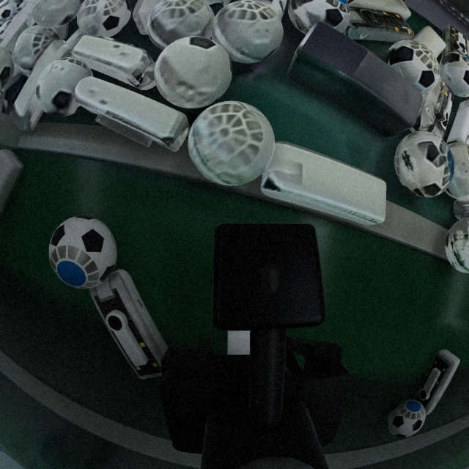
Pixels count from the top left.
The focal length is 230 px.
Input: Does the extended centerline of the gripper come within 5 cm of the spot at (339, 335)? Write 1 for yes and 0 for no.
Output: 0
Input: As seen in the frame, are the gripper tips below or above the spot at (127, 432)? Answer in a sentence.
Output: The gripper tips appear above the spot at (127, 432) in the frame.
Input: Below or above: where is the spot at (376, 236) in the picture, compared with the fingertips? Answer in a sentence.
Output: The spot at (376, 236) appears above the fingertips in the picture.
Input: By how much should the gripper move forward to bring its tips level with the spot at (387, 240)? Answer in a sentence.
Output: I'd say 0.7 cm.
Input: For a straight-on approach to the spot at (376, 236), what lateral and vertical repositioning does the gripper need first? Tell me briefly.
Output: 12.9 cm right and 9.9 cm up.
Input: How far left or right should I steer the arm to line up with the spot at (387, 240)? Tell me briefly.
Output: 14.4 cm right.
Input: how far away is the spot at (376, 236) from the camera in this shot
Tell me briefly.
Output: 20.1 cm.
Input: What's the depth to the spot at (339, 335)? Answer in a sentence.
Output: It's roughly 21.3 cm from the lens.
